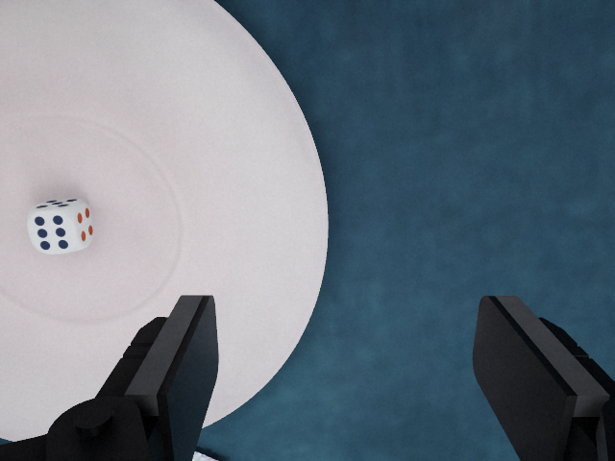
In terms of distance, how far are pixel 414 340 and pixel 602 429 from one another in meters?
0.157

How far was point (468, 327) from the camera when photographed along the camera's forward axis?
0.723 ft

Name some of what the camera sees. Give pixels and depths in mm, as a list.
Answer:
- white die (49,218): 173 mm

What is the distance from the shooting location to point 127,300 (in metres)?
0.203

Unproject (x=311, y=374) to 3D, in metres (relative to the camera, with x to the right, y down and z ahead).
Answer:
(0.002, 0.068, 0.224)

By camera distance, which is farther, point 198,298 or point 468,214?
point 468,214

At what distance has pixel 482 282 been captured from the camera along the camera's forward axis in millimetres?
214

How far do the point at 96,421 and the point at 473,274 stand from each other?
0.589 feet

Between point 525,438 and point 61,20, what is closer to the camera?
point 525,438

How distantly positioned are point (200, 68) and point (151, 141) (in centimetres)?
3.3

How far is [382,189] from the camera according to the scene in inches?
7.80

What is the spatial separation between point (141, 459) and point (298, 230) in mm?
130

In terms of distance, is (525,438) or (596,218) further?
(596,218)

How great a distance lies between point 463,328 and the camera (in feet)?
0.724

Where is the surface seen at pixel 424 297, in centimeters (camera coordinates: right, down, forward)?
(5.3, 3.0, 21.4)

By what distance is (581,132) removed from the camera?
19.4 centimetres

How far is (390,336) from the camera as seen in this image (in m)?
0.220

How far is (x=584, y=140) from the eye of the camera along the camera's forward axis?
19.6cm
